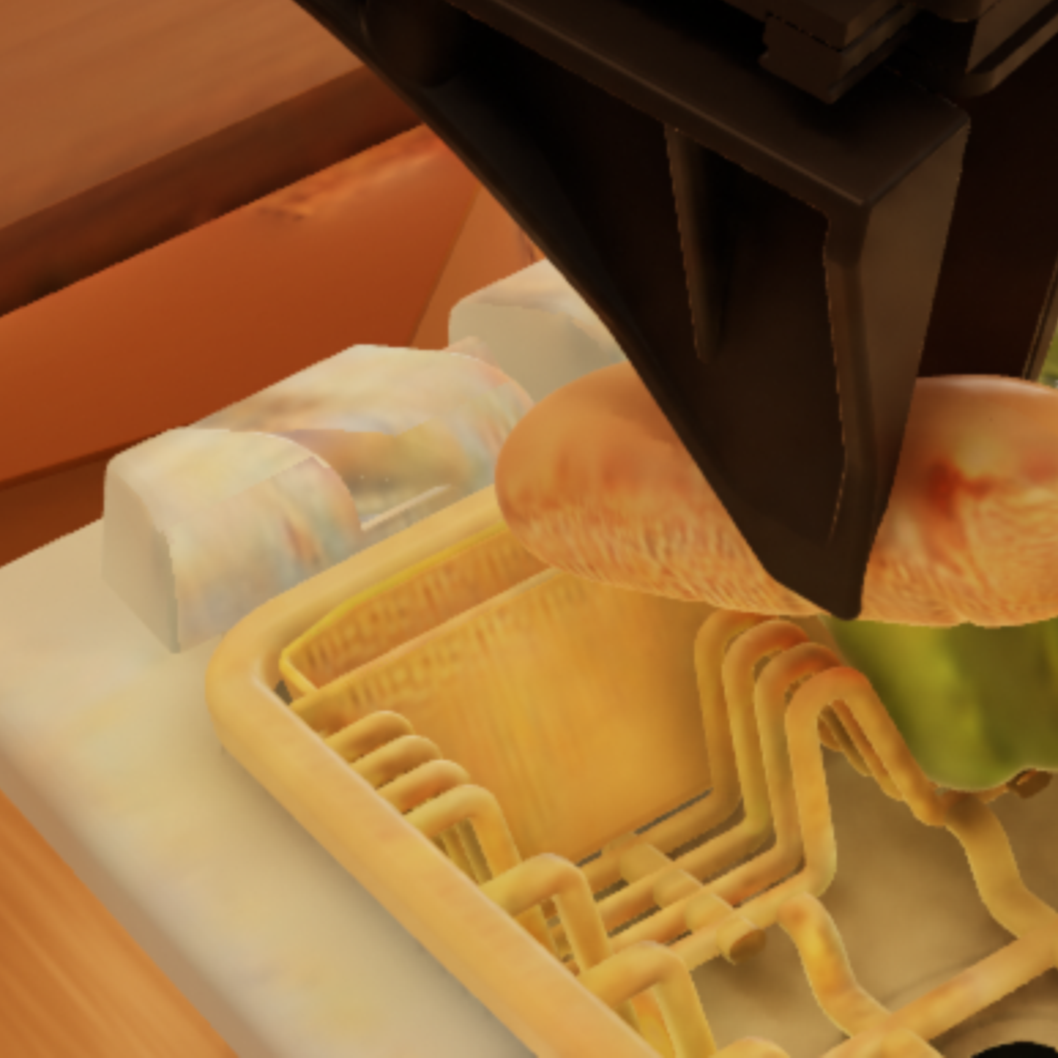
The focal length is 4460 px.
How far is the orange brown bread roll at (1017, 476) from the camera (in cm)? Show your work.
Actual size ≈ 2.8 cm
Endpoints: (996, 625), (1031, 383)
Size in pixels = √((1031 - 996)² + (625 - 383)²) = 245 px
Distance = focal length × actual size / size in pixels = 4460 × 2.8 / 245 = 51.0 cm
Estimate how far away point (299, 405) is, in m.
0.642
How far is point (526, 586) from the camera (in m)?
0.607
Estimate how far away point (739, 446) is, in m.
0.501
